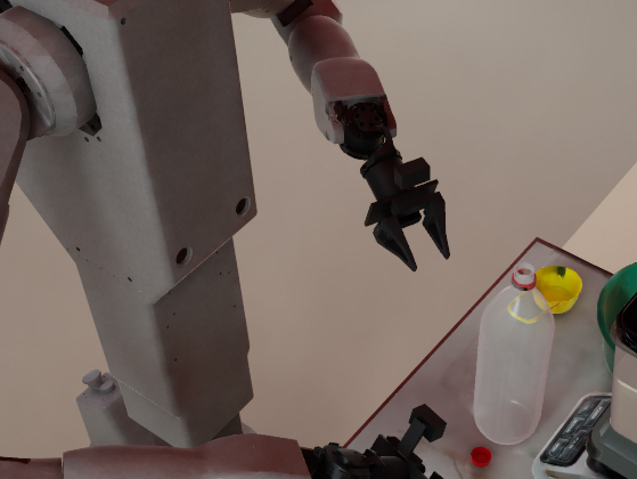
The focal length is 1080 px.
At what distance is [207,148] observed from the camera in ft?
4.574

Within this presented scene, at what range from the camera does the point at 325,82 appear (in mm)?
1572

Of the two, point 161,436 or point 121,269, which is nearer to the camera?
point 121,269

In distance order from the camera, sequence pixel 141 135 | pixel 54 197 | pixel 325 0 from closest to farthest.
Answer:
pixel 141 135
pixel 54 197
pixel 325 0

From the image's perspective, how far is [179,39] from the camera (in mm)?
1267

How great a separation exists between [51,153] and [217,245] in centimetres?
24.9

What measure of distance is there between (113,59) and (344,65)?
1.599 ft

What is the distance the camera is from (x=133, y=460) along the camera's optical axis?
3.936 feet

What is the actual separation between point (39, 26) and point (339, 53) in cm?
53.9

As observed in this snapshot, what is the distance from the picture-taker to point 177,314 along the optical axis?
5.242ft

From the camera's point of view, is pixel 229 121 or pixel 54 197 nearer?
pixel 229 121

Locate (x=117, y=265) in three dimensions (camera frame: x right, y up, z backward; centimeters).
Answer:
(-27.9, -3.6, -151.4)

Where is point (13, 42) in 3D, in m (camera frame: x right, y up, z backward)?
(-0.341, 0.219, -1.236)

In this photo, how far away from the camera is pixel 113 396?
2075 mm

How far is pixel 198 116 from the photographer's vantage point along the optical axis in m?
1.353

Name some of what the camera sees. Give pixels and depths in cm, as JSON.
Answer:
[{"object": "empty clear plastic bottle", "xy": [516, 327], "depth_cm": 141.9}]

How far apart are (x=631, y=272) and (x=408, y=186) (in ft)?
1.656

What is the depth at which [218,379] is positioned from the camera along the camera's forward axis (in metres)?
1.769
